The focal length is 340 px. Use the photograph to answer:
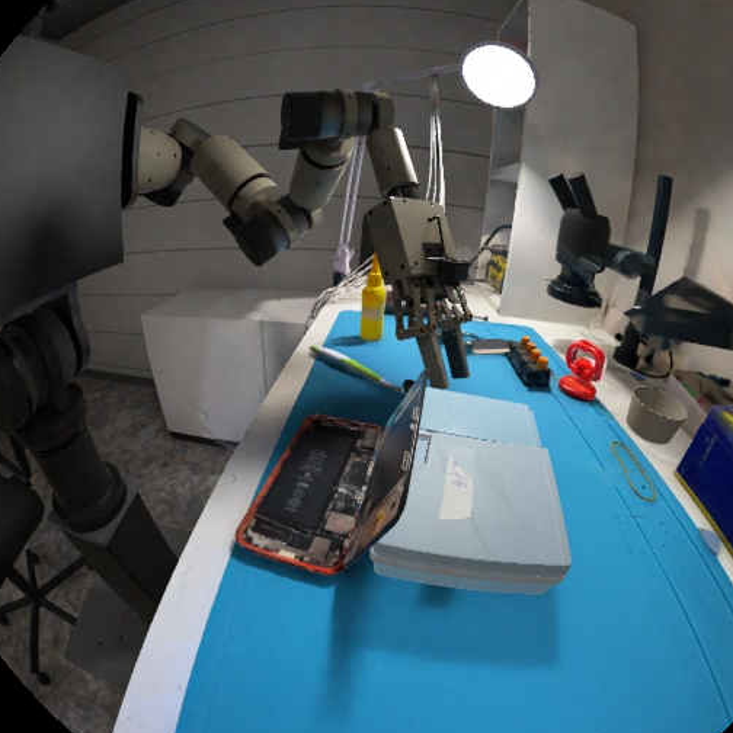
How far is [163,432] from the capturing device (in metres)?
1.600

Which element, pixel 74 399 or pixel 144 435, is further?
pixel 144 435

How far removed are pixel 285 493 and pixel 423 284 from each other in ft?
0.740

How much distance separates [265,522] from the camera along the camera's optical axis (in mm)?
206

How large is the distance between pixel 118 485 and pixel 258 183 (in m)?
0.521

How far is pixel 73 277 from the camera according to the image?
279 mm

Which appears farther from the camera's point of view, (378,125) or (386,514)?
(378,125)

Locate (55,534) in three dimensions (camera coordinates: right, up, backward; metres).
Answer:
(-1.323, -0.705, -0.900)

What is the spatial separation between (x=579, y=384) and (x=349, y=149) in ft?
1.368

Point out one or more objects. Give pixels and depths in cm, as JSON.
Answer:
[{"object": "short hollow cylinder", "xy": [643, 415], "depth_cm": 28.8}, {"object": "red suction cup", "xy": [573, 389], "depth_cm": 37.2}, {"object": "black microscope", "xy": [588, 249], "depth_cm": 41.5}, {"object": "black chair", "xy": [38, 502], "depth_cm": 57.3}]

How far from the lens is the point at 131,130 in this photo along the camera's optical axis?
0.310 metres

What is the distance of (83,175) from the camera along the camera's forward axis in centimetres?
25.2

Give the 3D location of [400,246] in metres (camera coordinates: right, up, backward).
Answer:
(0.031, 0.112, -0.305)

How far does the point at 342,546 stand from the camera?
19.5cm

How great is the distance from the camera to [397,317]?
1.099ft

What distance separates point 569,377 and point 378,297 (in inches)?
11.17

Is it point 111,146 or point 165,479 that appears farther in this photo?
point 165,479

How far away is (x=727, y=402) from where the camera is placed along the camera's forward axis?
27.2cm
